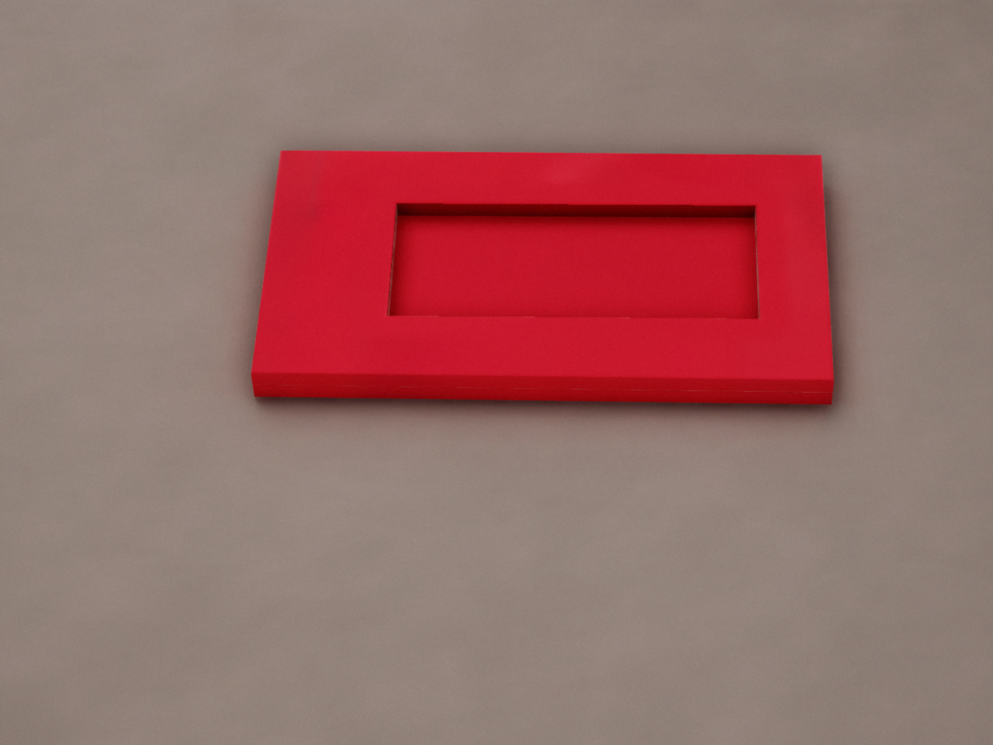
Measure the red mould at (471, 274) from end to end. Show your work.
Physical span ≈ 20.3 cm
Endpoints: (264, 272), (828, 279)
Span in the image = √((828 − 264)² + (279 − 272)²) = 564 px
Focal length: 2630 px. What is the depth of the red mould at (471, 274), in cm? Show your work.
Distance = focal length × physical span ÷ span in the image = 2630 × 20.3 ÷ 564 = 94.7 cm
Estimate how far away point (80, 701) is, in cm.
85.0
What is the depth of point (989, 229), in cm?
97.2
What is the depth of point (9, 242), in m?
0.982
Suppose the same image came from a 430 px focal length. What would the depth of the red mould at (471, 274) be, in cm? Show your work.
Distance = focal length × physical span ÷ span in the image = 430 × 20.3 ÷ 564 = 15.5 cm
